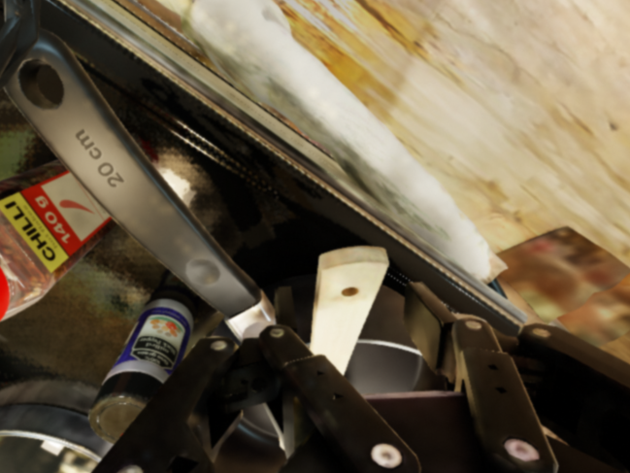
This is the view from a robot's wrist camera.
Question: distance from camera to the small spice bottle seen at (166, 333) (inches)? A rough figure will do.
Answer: 11 inches

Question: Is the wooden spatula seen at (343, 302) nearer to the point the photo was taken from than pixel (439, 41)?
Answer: yes

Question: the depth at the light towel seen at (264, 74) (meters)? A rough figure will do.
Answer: 0.32 meters

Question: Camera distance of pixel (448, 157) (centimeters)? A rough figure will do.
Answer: 125 centimeters

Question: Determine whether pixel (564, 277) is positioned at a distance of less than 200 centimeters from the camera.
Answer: yes

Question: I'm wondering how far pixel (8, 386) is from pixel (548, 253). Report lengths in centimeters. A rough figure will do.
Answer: 141 centimeters

